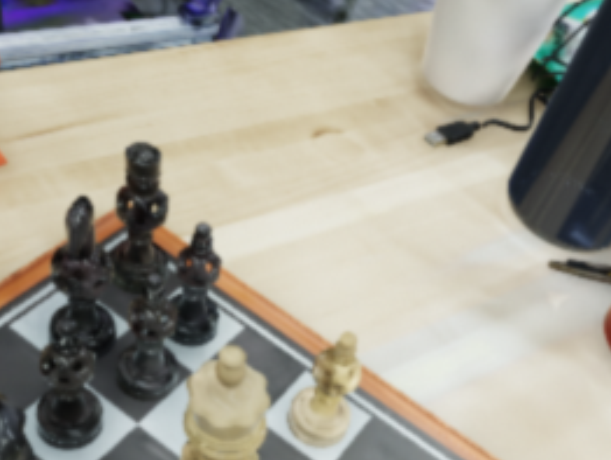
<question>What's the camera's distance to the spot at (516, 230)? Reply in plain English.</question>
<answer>0.541 m or so.</answer>
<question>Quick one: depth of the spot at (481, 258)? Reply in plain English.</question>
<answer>It's roughly 0.512 m from the lens.</answer>
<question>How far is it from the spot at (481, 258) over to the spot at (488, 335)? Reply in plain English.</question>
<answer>roughly 0.066 m</answer>
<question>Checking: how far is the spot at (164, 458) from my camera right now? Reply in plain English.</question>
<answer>Somewhere near 0.336 m.</answer>
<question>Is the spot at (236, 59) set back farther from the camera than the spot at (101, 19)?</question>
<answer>No.</answer>
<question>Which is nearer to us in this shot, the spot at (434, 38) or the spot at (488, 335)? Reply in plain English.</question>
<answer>the spot at (488, 335)</answer>
